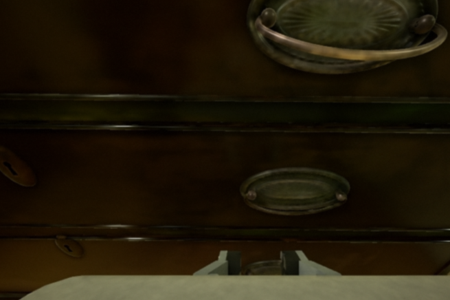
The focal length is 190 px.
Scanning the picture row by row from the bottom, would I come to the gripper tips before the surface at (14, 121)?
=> yes
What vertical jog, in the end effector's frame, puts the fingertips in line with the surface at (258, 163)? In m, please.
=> 0.070 metres up
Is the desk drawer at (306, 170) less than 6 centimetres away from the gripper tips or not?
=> no
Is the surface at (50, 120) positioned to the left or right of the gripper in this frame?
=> left
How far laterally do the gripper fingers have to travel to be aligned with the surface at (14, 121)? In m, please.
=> 0.192 metres to the left
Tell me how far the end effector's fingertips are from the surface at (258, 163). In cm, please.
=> ~7.5 centimetres
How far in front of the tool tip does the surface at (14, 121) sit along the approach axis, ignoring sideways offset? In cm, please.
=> ~0.9 centimetres
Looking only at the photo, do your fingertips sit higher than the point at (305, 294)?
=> yes
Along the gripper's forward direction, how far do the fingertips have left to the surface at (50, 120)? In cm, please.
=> ~0.8 centimetres
